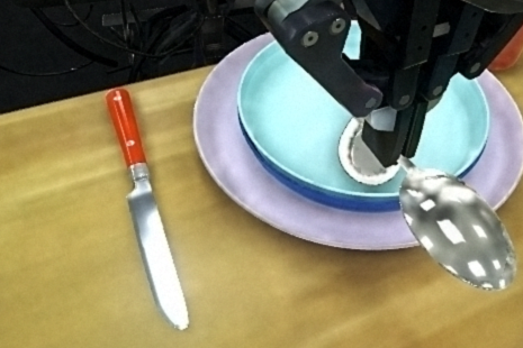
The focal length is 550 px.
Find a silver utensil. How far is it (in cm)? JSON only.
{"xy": [444, 213], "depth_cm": 22.2}
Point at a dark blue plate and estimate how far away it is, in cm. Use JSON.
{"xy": [350, 205], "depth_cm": 34.4}
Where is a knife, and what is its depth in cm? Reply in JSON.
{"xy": [155, 256], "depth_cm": 32.6}
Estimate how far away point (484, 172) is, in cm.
39.0
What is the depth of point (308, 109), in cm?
41.7
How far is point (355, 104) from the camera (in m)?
0.20
